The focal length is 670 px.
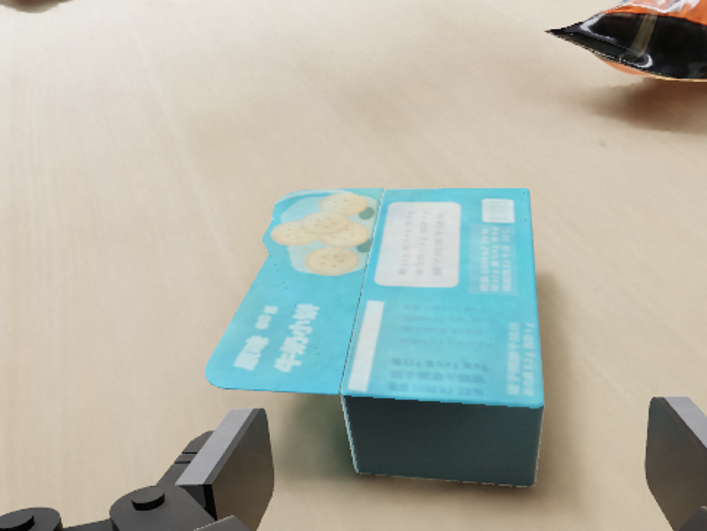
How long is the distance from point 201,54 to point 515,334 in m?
0.434

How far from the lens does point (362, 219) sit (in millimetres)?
266

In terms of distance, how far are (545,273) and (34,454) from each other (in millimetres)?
212

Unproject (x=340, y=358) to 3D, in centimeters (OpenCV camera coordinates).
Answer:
(-0.3, 2.9, 20.3)

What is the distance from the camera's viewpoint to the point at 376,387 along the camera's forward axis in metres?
0.191

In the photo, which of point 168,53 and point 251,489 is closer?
point 251,489

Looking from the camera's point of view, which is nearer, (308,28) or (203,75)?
(203,75)

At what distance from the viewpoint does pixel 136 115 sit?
0.475 m

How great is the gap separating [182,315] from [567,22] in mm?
405

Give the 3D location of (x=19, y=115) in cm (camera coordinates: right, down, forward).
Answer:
(-22.3, -9.6, 49.5)

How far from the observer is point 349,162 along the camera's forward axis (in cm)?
39.1

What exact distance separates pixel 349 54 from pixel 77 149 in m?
0.207

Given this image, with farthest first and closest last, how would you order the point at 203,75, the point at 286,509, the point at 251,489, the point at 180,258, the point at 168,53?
the point at 168,53 > the point at 203,75 > the point at 180,258 > the point at 286,509 > the point at 251,489

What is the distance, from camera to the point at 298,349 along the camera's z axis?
20.9cm

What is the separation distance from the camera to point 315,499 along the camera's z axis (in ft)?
0.678

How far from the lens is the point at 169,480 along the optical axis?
0.406 ft

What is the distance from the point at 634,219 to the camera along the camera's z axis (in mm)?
314
